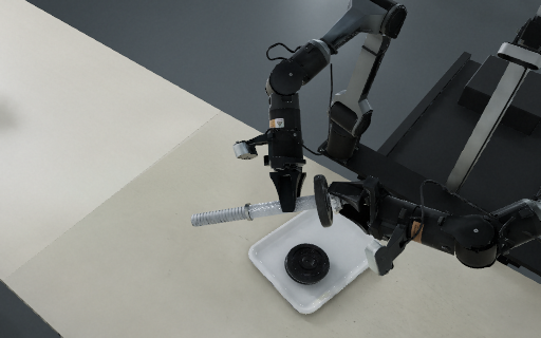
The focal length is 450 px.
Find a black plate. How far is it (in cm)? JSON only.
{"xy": [316, 255], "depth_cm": 98.0}
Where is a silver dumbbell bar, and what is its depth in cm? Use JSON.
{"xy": [213, 216], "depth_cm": 83.1}
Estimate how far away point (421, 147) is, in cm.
127.0
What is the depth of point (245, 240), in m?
1.030
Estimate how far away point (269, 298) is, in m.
0.936
